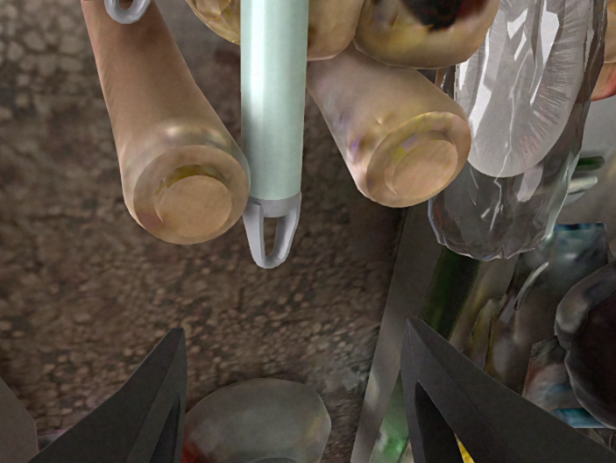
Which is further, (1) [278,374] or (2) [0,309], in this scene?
(1) [278,374]

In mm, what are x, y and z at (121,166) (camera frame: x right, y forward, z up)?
(-74, 256, 26)

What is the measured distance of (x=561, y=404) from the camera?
0.601 metres

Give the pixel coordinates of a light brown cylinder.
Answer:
(188, 160)

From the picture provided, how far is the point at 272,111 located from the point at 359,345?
0.733 m

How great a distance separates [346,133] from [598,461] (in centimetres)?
21.4

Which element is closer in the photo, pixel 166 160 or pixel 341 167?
pixel 166 160

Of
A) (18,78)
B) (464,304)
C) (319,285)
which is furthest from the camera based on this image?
(319,285)

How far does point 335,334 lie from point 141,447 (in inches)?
32.24

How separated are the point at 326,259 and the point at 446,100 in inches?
20.86

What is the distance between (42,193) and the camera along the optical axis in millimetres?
591

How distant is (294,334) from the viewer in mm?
878

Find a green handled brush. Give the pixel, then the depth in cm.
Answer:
[272, 7], 23.8 cm

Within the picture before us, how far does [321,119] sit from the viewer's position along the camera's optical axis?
65.3 centimetres

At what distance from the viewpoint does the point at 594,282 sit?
52.2 cm

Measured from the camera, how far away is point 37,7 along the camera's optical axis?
485 millimetres

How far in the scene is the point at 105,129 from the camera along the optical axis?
0.572m

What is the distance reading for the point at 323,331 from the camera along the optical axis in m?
0.896

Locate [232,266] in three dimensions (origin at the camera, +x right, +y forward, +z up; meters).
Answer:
(-0.087, 0.746, -0.040)
